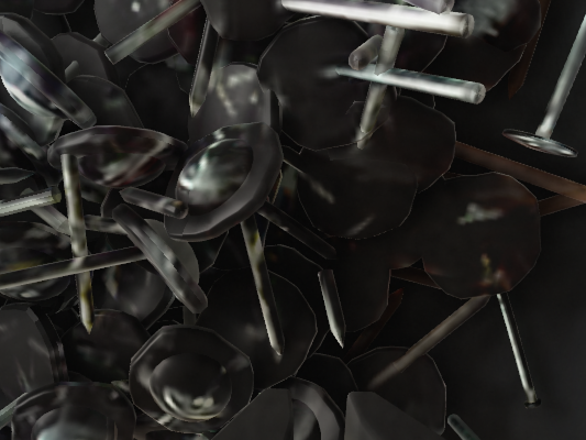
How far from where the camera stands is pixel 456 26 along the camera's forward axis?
0.102 metres

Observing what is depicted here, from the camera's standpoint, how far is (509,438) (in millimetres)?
171

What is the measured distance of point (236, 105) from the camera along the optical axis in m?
0.143

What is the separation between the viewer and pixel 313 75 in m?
0.133

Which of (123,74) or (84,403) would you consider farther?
(123,74)

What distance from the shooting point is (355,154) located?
0.144 m

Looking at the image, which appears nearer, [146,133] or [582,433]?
[146,133]

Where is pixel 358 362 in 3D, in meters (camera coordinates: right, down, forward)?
(0.016, 0.035, 0.167)

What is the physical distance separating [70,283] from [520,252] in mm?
99

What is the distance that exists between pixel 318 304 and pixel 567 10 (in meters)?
0.086

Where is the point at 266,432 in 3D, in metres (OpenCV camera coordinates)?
(-0.003, 0.026, 0.084)

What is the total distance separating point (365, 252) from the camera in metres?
0.163

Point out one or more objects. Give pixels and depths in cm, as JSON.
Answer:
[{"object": "roofing nail", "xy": [221, 193], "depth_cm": 12.1}, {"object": "silver nail", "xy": [585, 30], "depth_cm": 14.6}]

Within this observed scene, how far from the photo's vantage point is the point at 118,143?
4.94 inches

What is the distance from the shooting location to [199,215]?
123 millimetres

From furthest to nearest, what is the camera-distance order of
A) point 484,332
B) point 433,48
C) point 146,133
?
point 484,332
point 433,48
point 146,133

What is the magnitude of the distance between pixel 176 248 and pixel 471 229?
0.066 meters

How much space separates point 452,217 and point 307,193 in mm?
33
